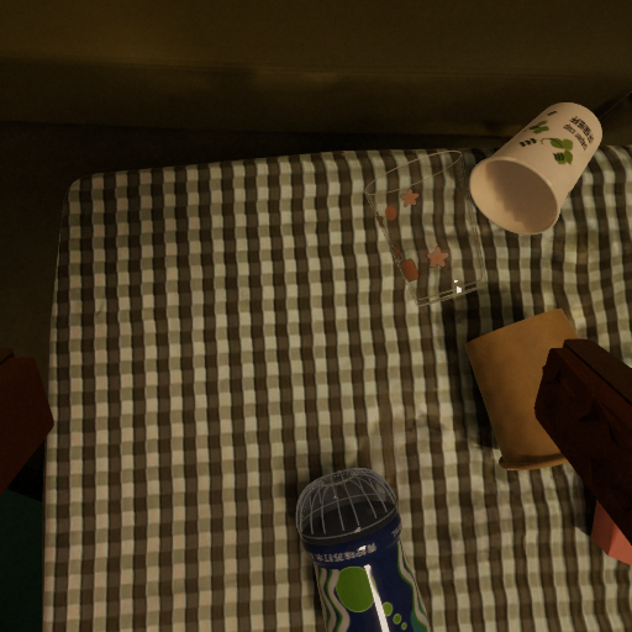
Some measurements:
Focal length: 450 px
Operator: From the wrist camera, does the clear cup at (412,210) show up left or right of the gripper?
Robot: right
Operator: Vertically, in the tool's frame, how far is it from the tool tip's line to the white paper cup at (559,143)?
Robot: 14 mm up
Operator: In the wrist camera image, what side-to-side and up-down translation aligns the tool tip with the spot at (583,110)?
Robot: 211 mm right, 35 mm up
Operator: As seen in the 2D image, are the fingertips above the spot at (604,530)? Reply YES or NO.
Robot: YES
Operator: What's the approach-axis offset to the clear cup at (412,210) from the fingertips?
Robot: 256 mm
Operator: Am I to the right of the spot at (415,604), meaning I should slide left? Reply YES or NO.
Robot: NO
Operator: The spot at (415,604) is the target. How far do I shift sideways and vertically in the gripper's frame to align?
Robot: 70 mm right, 250 mm down
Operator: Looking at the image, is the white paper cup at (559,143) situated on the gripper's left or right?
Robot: right
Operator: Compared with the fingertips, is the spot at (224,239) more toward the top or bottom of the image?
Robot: top
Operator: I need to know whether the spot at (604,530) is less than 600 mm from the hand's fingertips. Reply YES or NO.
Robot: YES
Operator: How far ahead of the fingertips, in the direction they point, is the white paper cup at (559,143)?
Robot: 283 mm
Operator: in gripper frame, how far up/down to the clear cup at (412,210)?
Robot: 27 mm down
